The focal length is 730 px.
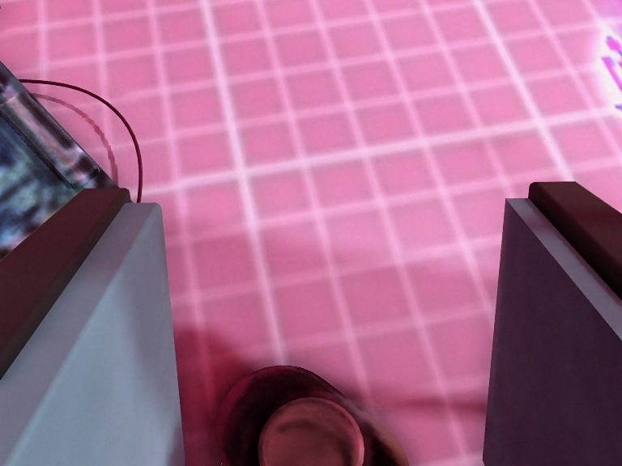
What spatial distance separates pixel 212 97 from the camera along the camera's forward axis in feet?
0.401

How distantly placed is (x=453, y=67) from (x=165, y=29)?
0.052m

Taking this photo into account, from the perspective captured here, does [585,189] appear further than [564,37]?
No

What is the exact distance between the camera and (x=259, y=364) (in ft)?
0.318

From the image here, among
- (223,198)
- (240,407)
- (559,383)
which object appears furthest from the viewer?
(223,198)

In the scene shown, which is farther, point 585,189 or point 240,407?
point 240,407

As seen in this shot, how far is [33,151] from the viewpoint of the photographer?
0.362 feet

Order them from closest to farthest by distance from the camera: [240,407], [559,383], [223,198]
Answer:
1. [559,383]
2. [240,407]
3. [223,198]

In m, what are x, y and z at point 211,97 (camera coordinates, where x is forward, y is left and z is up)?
(0.122, 0.017, 0.023)

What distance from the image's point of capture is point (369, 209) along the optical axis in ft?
0.362

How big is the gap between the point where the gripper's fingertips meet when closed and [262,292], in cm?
3.5

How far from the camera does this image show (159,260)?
6.3cm

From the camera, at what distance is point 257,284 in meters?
0.103

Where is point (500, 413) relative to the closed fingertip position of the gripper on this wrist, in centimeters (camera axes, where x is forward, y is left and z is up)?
(-0.3, -1.6, -0.6)

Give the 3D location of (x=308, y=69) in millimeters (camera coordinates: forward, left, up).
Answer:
(126, 0, 28)

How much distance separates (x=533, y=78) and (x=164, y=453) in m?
0.092

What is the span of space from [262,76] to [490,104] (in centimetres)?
3.9

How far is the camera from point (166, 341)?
0.065m

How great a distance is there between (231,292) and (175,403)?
3.5 centimetres

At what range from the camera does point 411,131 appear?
4.66 inches

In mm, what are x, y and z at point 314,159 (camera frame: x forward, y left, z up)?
(115, -1, 12)

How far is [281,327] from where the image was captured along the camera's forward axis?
0.100m

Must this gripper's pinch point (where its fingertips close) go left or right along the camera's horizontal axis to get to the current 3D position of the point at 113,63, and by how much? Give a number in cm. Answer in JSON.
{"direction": "left", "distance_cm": 3.6}

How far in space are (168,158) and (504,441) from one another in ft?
0.233

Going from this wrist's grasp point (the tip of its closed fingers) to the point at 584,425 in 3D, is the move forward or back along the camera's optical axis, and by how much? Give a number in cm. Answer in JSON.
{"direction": "back", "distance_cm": 2.3}

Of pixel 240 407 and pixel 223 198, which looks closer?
pixel 240 407

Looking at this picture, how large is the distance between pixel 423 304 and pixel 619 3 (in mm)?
74
